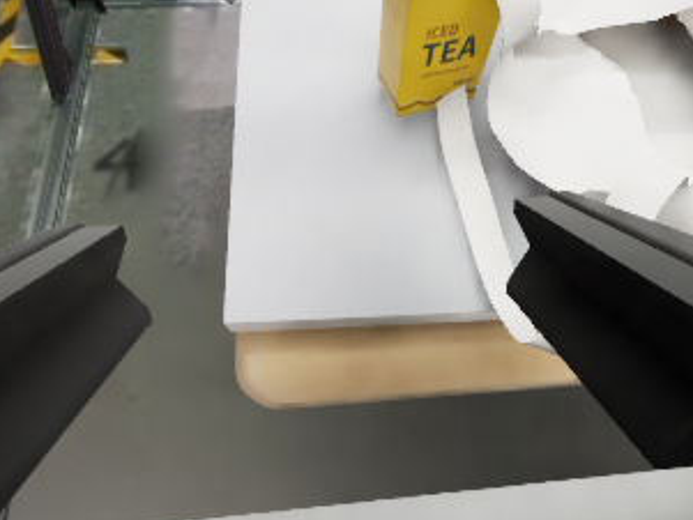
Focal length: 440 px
Seen from the camera, which is farther off, the surface at (631, 72) or the surface at (295, 240)?
surface at (631, 72)

From where this photo was taken, how far away is the surface at (54, 44)? (in inches) No need to be exact.
45

How far into the scene is the surface at (482, 309), counting from the camera? (in inches) No need to be exact.
10

What's the depth of the surface at (381, 97) in this frame? (in inches) No need to be exact.
13

Not the pixel distance, the real one: how far is the surface at (54, 44) from the surface at (381, 97)? (in inches) No need to be exact.
45

What is the distance between the camera and the surface at (631, 111)? (in inches) No need to be exact.
10

Can you measure the surface at (631, 111) to the surface at (482, 309)? (in inches) No need to be exact.
6

